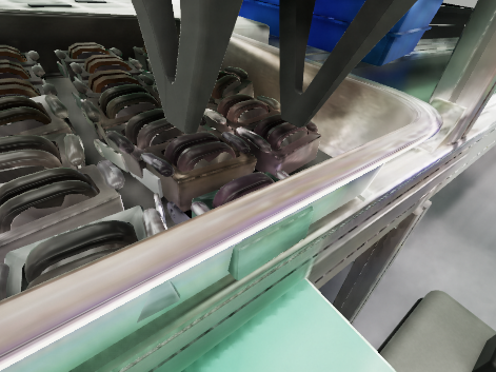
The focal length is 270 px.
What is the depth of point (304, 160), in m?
0.180
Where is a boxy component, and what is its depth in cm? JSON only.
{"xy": [270, 245], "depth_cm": 11.3}
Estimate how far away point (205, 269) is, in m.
0.098
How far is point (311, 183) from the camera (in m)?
0.088
